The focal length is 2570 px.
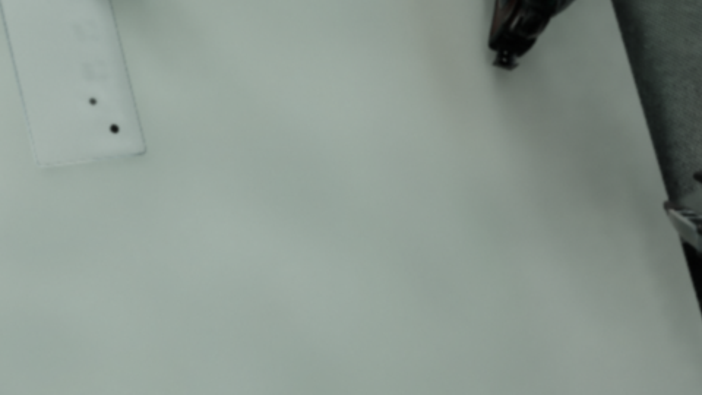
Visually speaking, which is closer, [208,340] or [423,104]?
[208,340]

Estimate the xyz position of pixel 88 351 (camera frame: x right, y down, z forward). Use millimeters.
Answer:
(-248, 146, 2431)

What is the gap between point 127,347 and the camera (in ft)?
8.03

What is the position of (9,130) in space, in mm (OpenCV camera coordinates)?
(-328, -64, 2474)

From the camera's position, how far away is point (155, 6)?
101.48 inches

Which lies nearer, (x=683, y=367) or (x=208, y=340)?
(x=208, y=340)

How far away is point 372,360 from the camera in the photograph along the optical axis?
8.341 ft

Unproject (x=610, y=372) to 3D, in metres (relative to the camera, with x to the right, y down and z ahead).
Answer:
(0.267, 0.180, 2.642)

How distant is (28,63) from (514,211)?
52.7 centimetres

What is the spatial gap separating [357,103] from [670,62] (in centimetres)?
40.4

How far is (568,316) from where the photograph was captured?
264.4 cm

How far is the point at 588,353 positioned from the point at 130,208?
50.2cm

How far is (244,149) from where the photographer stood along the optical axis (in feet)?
8.41

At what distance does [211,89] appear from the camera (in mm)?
2571

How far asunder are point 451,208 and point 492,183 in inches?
2.28

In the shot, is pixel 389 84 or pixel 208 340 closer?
pixel 208 340

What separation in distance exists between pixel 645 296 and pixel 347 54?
40.2cm

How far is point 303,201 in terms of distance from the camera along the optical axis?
2570 millimetres

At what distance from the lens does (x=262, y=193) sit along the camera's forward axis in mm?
2556

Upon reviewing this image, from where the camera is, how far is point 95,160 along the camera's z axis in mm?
2498

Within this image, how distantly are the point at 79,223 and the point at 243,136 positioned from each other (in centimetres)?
20.0
